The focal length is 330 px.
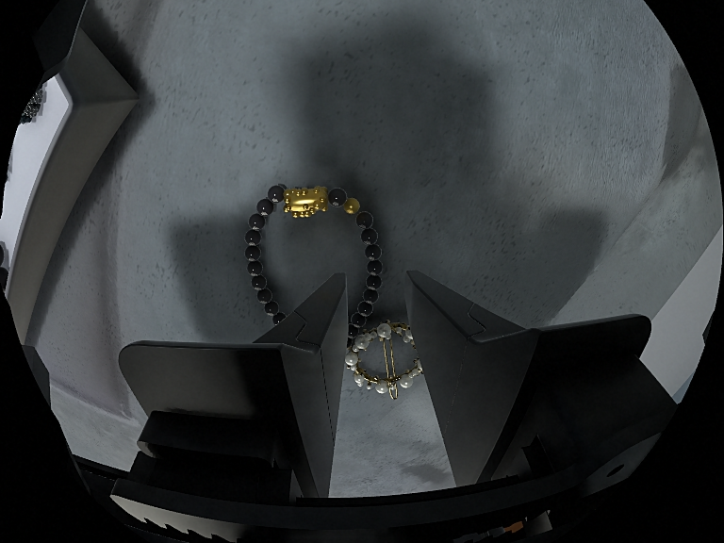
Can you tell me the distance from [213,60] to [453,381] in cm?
12.2

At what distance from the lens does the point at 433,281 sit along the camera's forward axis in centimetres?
9.9

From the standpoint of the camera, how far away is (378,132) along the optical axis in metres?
0.105

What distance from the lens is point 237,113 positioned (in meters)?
0.098

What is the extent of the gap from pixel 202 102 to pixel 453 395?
0.120 meters

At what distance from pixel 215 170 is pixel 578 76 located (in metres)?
0.145

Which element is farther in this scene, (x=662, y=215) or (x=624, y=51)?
(x=662, y=215)

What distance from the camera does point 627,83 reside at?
0.308 ft

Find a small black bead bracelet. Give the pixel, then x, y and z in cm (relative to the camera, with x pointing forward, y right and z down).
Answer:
(308, 205), at (10.6, -1.8, -2.2)

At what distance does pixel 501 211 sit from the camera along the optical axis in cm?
12.2

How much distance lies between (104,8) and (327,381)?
157mm

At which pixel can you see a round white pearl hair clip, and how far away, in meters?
[407, 382], 0.150 meters

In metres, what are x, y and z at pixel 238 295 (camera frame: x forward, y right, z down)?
(0.132, -0.052, 0.010)

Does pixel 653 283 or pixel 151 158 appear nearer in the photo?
pixel 151 158

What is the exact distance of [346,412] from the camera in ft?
0.564

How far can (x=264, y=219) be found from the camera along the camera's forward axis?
0.370 ft

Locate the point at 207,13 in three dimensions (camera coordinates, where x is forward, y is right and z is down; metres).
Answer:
(0.080, -0.053, -0.088)

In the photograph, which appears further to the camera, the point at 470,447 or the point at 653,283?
the point at 653,283

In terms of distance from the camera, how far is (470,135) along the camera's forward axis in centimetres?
10.7
